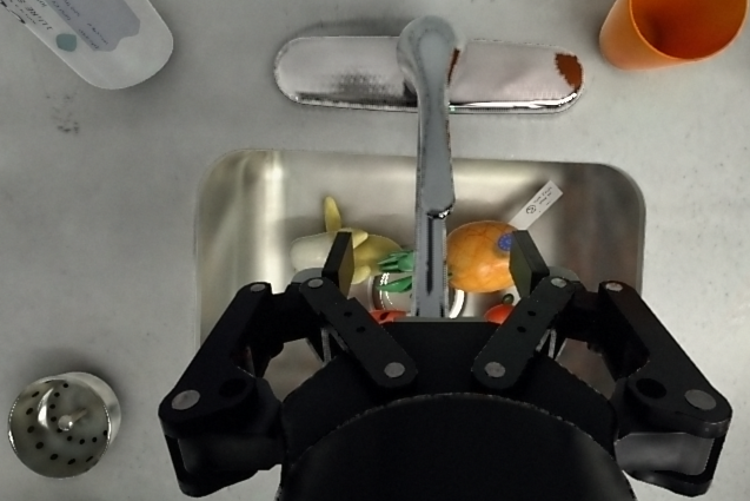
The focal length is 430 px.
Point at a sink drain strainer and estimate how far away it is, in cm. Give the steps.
Pixel: (53, 409)
Edges: (27, 386), (100, 459)
Span in pixels = √((100 − 27)² + (459 − 386)²) = 103 px
Real span ≈ 8.2 cm
Depth = focal length × real span / span in pixels = 430 × 8.2 / 103 = 34.2 cm
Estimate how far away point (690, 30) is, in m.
0.33
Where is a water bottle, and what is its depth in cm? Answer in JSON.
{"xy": [90, 6], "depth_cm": 27.6}
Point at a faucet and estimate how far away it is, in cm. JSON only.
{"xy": [432, 46], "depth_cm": 24.4}
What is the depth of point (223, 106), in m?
0.36
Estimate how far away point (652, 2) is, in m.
0.34
